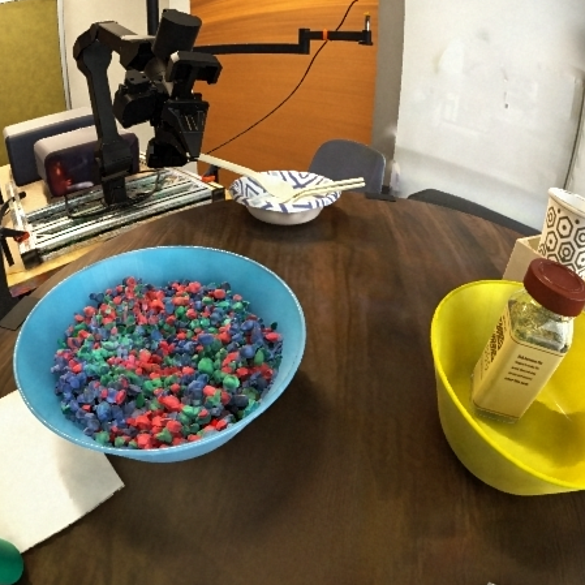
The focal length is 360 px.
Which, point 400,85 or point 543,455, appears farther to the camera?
point 400,85

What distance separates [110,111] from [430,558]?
83.7 cm

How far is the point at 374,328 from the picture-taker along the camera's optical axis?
0.994ft

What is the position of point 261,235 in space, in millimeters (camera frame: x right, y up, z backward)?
(-38, 70, -430)

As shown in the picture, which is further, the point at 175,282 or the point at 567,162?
the point at 567,162

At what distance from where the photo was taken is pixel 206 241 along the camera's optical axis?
0.410 metres

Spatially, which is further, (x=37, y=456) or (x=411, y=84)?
(x=411, y=84)

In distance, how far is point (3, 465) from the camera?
0.155 meters

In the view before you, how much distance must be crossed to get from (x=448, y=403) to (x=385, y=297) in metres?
0.176

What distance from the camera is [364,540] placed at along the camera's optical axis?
16.0 cm

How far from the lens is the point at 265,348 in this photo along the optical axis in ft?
0.714

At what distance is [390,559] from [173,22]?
55.8 centimetres

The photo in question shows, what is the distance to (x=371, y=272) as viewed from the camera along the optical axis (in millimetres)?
375

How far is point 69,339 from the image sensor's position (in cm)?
20.4

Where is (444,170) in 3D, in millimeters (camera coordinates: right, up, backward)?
(811, 620, -1684)

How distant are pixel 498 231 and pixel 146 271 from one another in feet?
1.660

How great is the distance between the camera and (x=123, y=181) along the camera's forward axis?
70.1 centimetres
